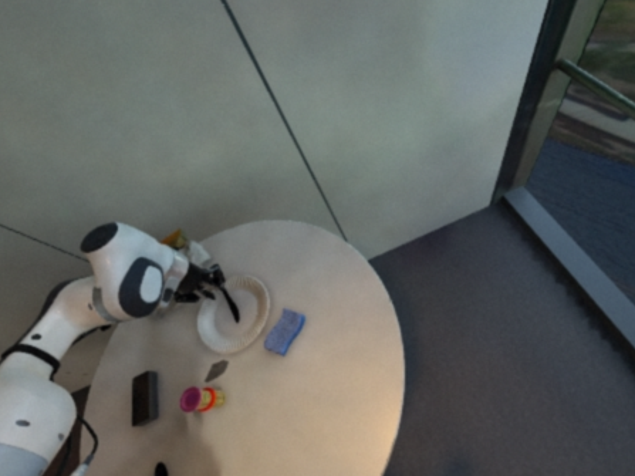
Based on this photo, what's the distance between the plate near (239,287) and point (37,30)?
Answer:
roughly 29 inches
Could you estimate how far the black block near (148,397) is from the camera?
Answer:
roughly 32 inches
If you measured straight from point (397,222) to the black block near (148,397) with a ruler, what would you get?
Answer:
roughly 56 inches
